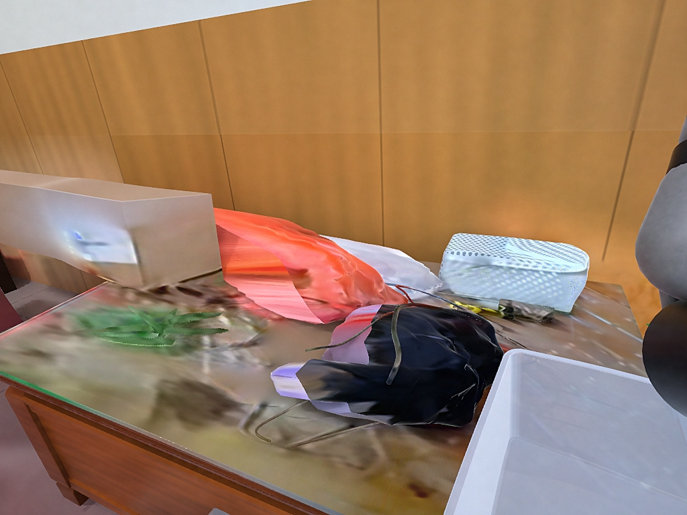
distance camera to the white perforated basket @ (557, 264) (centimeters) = 84.8
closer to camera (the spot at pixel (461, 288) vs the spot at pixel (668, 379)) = spot at pixel (668, 379)
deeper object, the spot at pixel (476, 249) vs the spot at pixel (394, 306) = spot at pixel (476, 249)
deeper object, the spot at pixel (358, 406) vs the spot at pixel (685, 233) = spot at pixel (358, 406)
